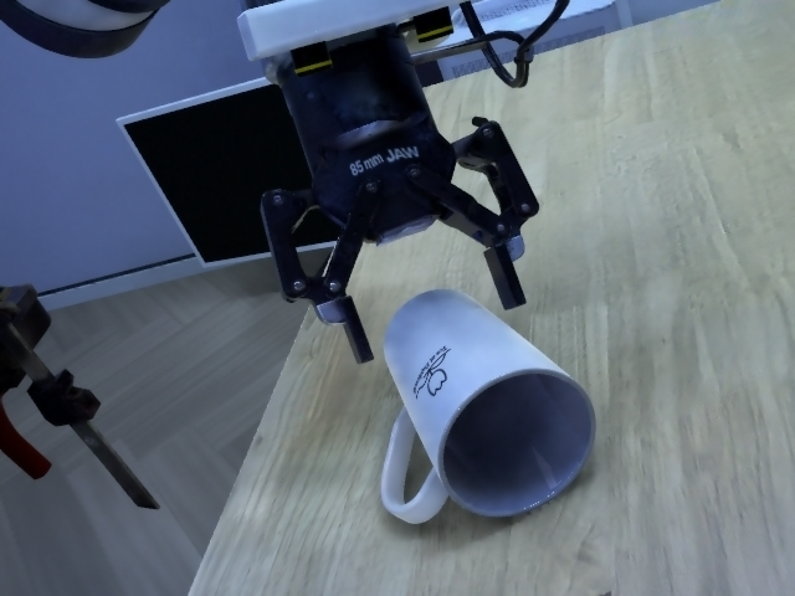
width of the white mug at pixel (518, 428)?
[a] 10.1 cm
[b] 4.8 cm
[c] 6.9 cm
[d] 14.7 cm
[a]
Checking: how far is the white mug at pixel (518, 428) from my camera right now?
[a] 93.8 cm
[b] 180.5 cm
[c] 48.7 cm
[c]
